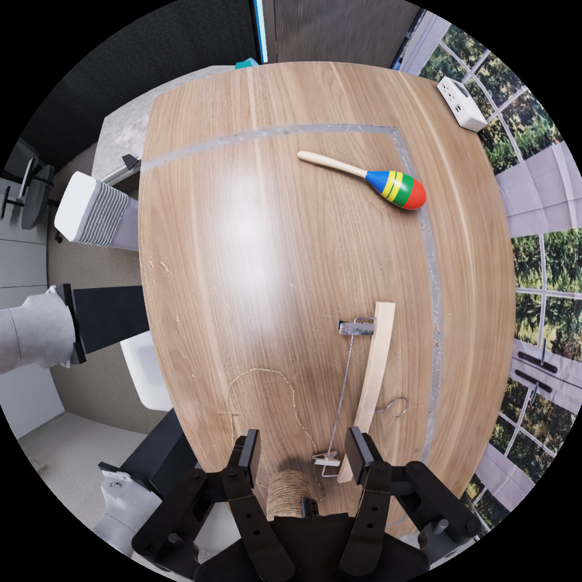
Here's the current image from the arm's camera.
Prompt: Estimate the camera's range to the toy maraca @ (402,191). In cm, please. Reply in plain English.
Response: The distance between the lens and the toy maraca @ (402,191) is 23.8cm.

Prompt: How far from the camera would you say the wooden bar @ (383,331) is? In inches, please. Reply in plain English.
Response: Measured from the camera, the wooden bar @ (383,331) is 10.7in away.

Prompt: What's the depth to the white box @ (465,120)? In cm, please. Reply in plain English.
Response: Relative to the camera, the white box @ (465,120) sits at a depth of 24.5cm.

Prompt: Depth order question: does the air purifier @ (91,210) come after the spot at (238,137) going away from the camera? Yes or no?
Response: yes

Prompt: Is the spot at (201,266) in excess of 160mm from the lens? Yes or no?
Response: yes

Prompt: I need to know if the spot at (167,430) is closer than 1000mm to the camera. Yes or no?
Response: yes

